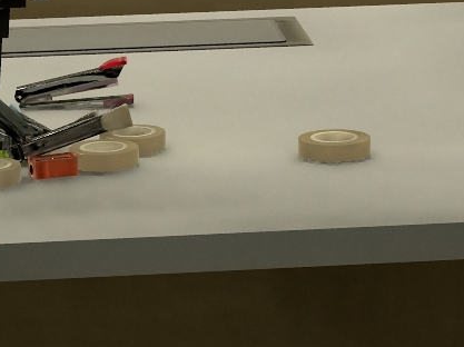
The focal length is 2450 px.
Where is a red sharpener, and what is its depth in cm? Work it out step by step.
Position in the image: (53, 165)
Endpoints: (28, 168), (77, 163)
Size in the image = √((77 − 28)² + (168 − 163)²) = 49 px
True size ≈ 3.5 cm
Depth = focal length × true size / size in the image = 2450 × 3.5 / 49 = 175.0 cm
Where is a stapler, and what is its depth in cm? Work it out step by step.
Position in the image: (37, 147)
Endpoints: (10, 152), (130, 112)
Size in the image = √((130 − 10)² + (152 − 112)²) = 126 px
True size ≈ 9.5 cm
Depth = focal length × true size / size in the image = 2450 × 9.5 / 126 = 184.7 cm
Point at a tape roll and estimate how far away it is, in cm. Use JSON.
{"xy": [10, 171], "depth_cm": 170.1}
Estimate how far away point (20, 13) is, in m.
2.368
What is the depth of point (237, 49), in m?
2.173
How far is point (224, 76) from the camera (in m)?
2.060
